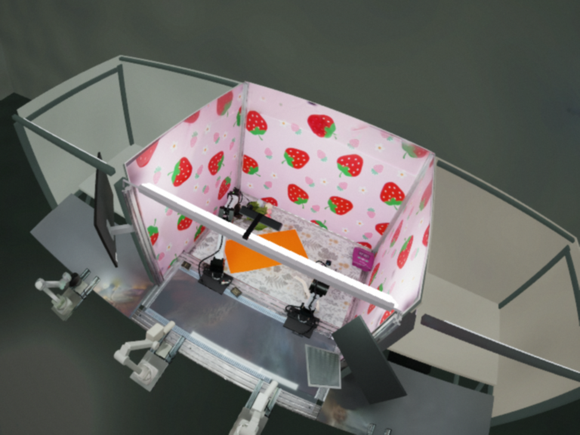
<question>please estimate depth for the purple packet at 363,261
No need to be exact.</question>
<answer>2.1 m</answer>
<question>please estimate depth for the spot at pixel 141,207
No need to be exact.</question>
<answer>1.3 m</answer>
<question>please estimate depth for the spot at pixel 143,364
No need to be exact.</question>
<answer>1.3 m</answer>
<question>please estimate depth for the spot at pixel 403,418
No need to be exact.</question>
<answer>1.4 m</answer>
